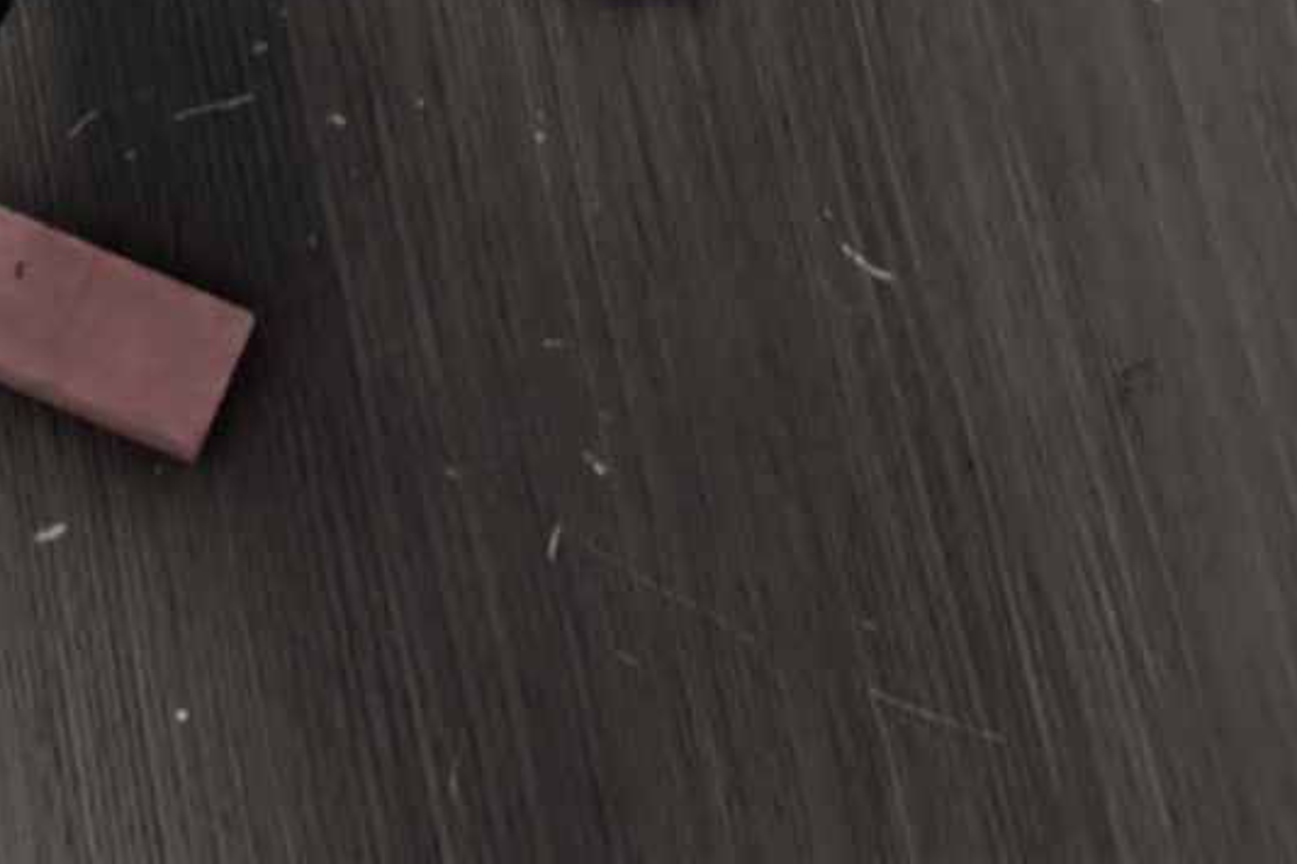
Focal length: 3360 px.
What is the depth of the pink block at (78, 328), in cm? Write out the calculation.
Actual size ≈ 3.1 cm
Opposite edges: (48, 401), (111, 253)
Size in the image = √((111 − 48)² + (401 − 253)²) = 161 px
Distance = focal length × actual size ÷ size in the image = 3360 × 3.1 ÷ 161 = 64.7 cm
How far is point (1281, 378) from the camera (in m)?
0.693
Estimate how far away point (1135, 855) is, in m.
0.655
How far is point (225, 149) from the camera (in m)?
0.673
